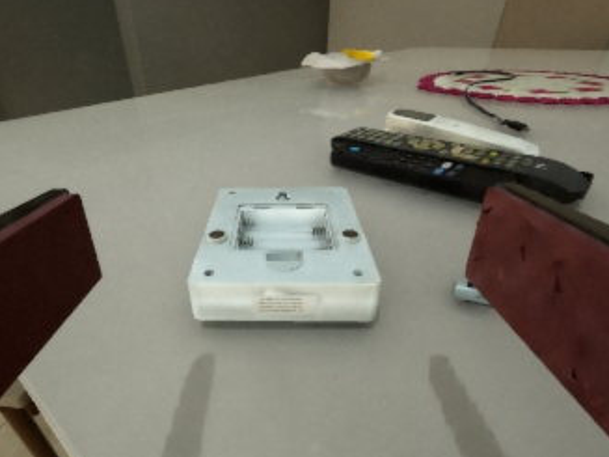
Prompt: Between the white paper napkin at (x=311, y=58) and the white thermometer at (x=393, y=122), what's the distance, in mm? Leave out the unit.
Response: 432

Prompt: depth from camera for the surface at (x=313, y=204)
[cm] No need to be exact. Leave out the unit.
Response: 21

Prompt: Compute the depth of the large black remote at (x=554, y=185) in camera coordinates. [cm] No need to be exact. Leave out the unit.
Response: 27

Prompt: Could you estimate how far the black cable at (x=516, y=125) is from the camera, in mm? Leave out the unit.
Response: 446

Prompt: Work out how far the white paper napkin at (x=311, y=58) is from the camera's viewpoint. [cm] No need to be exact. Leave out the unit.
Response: 73

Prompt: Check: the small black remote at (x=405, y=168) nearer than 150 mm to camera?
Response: no

